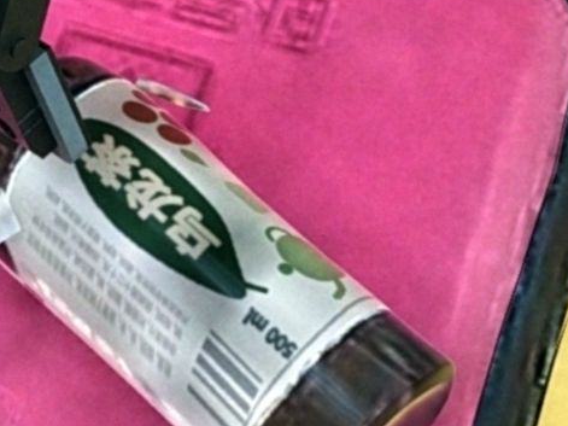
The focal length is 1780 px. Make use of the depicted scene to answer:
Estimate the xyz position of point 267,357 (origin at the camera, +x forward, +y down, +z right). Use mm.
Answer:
(473, 38, -5)

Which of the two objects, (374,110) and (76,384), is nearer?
(76,384)

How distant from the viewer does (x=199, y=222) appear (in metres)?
0.489

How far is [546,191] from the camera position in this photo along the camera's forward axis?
56.7cm

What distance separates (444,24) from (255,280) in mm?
152

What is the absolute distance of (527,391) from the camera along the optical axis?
539 mm

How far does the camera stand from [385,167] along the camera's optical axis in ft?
1.873

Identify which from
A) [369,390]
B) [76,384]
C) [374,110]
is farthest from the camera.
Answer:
[374,110]

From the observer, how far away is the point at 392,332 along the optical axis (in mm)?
483

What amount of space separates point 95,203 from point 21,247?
0.029 meters

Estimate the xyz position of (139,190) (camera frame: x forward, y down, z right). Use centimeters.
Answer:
(49.2, -0.6, -4.0)

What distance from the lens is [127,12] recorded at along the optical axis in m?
0.595

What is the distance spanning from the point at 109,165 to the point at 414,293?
0.369ft

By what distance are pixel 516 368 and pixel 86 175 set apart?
0.478 ft

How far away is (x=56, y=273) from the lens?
0.498 m

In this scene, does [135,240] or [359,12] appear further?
[359,12]

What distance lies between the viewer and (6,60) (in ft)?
1.243
